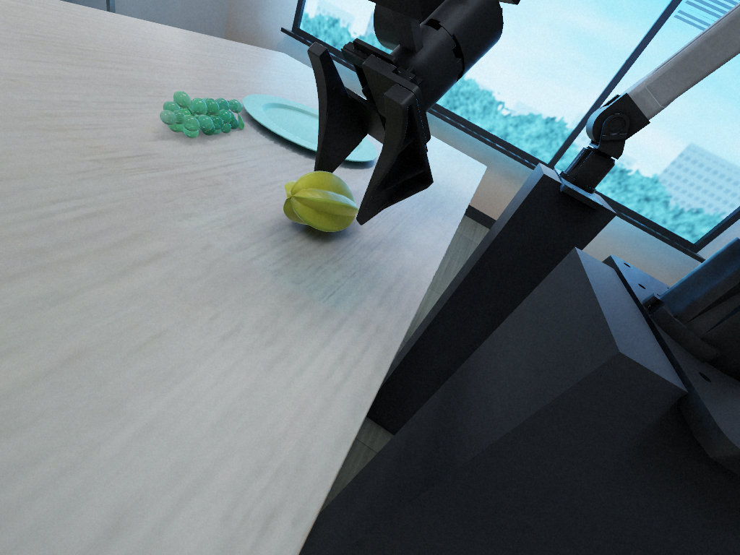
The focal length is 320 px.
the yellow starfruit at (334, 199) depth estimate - 0.300 m
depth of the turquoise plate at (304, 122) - 0.593 m
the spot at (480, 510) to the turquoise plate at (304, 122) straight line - 0.617 m
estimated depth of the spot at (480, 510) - 0.243 m
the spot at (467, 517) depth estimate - 0.253 m
